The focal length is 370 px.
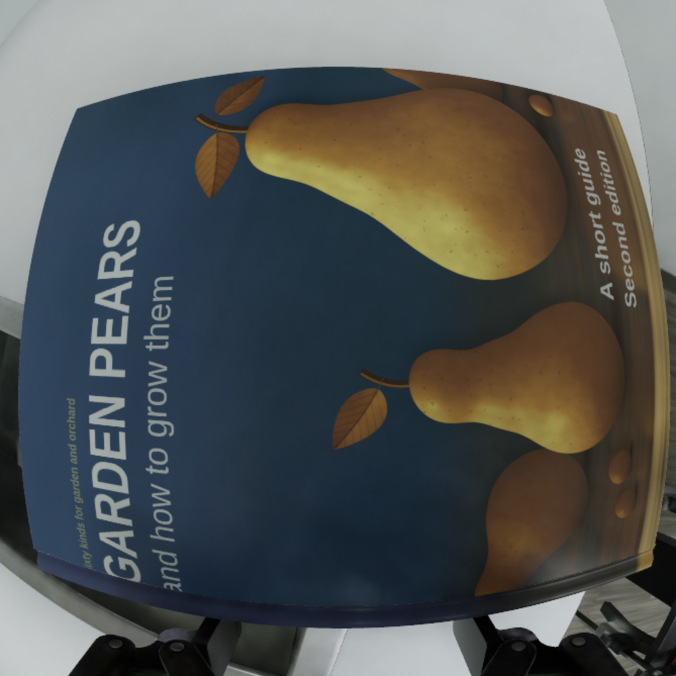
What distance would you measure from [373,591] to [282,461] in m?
0.048

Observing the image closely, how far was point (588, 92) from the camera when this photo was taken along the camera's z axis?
6.21 inches

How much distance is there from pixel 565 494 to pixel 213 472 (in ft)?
0.349

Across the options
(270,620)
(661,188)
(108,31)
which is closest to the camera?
(270,620)

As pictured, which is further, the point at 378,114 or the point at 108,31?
the point at 108,31

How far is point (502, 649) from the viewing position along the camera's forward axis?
7.5cm

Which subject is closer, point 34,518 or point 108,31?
point 34,518

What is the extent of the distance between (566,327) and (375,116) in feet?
0.300

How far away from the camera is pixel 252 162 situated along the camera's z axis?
10.7cm

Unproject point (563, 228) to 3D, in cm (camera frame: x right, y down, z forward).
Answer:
(7.4, -3.6, 10.4)

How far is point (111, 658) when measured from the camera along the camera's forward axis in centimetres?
6.3

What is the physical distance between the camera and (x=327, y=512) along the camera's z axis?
0.311 feet

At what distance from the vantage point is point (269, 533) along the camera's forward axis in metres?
0.094

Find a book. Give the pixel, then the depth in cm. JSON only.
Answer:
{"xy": [318, 302], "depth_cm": 10.1}

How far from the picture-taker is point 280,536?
0.094m

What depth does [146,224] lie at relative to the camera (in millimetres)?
105

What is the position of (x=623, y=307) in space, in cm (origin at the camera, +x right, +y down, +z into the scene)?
(9.7, -1.1, 10.1)

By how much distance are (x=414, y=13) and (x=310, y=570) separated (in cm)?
28.1
